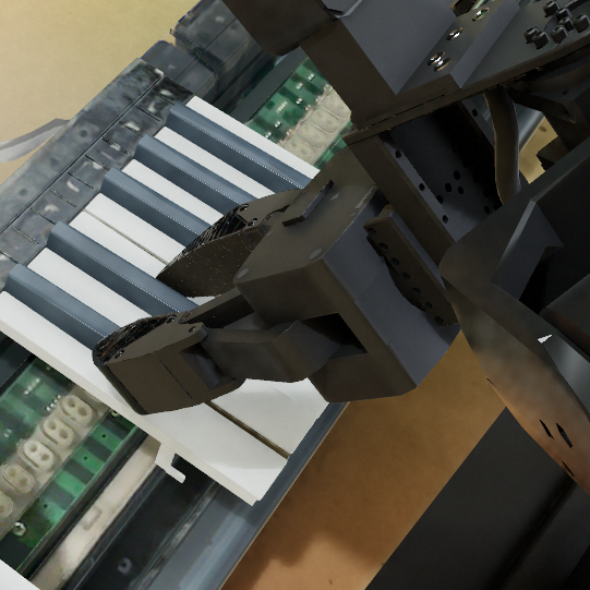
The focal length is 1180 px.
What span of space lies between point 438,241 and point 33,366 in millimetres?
242

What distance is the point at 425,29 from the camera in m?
0.33

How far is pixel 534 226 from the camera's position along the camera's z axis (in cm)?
26.4

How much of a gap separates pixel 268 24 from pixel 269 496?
10.57 inches

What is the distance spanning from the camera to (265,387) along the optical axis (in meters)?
0.50

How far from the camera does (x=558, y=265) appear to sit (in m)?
0.27

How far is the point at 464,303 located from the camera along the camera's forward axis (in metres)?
0.26

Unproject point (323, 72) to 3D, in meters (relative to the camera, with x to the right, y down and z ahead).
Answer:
(0.007, -0.061, 0.324)

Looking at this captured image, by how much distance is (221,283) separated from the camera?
0.49 m

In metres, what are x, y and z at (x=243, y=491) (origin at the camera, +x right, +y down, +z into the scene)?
(-0.021, 0.080, 0.480)

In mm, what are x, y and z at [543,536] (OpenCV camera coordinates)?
(224, 219, 1088)

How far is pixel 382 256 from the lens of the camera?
364 millimetres

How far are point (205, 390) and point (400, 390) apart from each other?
3.23 inches

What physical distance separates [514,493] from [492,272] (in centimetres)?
92.3

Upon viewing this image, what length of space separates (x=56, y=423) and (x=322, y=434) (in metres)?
0.13

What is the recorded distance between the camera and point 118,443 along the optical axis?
20.25 inches

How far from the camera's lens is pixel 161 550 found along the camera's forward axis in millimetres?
522
